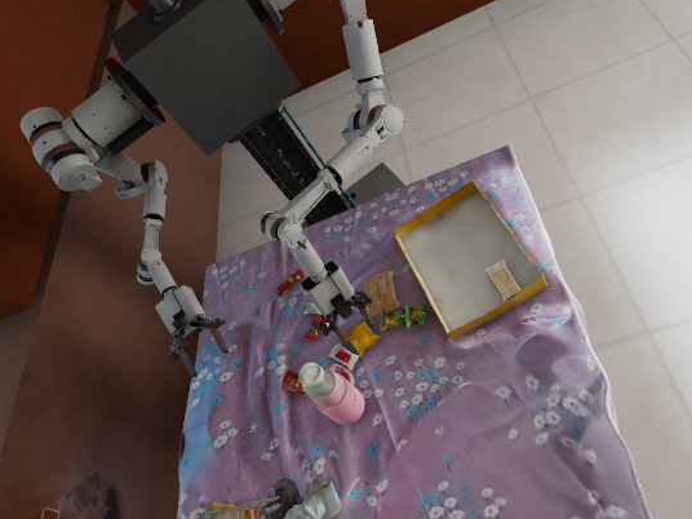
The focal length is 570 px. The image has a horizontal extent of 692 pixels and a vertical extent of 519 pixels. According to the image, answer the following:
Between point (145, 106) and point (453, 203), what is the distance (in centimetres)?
71.2

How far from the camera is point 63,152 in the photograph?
120.5 centimetres

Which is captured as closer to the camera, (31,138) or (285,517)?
(285,517)

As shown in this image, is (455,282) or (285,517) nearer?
(285,517)

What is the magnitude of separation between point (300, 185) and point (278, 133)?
8.18 inches

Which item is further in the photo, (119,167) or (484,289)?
(119,167)

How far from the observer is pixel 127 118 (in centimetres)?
122.8

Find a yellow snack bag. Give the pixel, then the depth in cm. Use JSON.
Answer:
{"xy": [363, 340], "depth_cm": 126.8}

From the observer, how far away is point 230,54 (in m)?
1.205

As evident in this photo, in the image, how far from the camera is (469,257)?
1272 mm

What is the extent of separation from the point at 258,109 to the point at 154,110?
0.224 m

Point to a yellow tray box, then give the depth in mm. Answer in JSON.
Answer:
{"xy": [480, 235], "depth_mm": 1285}

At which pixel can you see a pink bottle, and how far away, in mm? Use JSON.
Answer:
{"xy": [344, 396], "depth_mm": 1117}

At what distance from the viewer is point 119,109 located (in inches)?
47.66

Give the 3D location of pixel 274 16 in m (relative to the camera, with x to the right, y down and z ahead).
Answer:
(-0.148, -0.503, 1.195)

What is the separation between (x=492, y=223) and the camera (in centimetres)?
128.6

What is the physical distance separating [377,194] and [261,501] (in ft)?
3.946

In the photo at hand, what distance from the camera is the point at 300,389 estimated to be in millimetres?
1273

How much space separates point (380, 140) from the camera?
1203 mm

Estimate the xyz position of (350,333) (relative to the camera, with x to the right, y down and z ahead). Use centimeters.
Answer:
(1.0, 16.7, 129.1)
